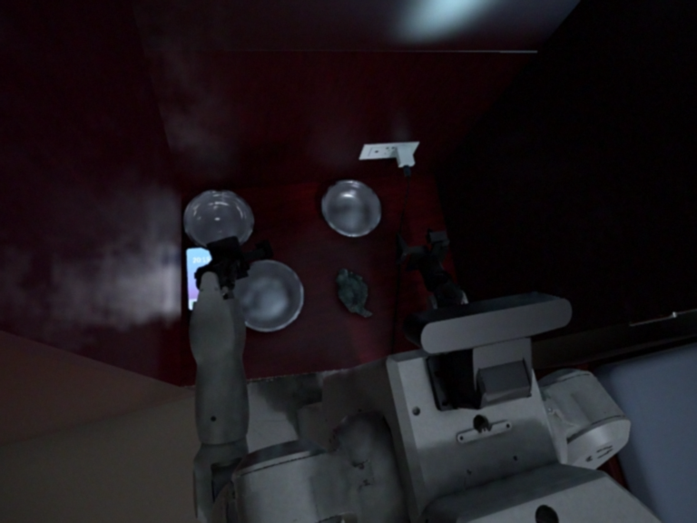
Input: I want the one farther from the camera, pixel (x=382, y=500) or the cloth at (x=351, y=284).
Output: The cloth at (x=351, y=284).
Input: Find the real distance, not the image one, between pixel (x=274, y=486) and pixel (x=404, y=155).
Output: Approximately 0.91 meters.
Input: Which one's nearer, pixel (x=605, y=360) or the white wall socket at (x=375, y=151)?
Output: The white wall socket at (x=375, y=151).
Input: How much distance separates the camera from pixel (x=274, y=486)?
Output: Approximately 0.50 meters.
